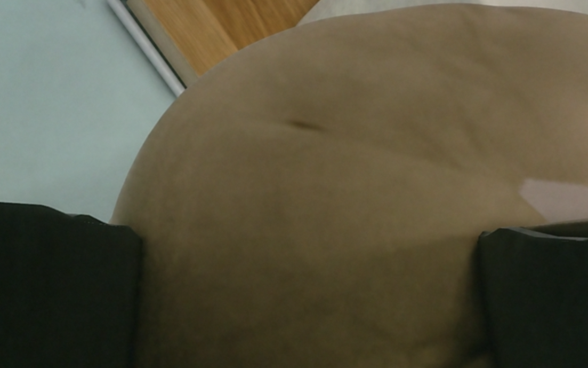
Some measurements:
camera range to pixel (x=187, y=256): 78 mm
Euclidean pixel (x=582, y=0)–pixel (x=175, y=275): 175 mm
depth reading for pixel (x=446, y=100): 93 mm
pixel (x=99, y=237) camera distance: 64 mm
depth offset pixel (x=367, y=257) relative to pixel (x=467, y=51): -24 mm
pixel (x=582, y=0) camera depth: 216 mm
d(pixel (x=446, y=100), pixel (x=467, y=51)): 12 mm
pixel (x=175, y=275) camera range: 77 mm
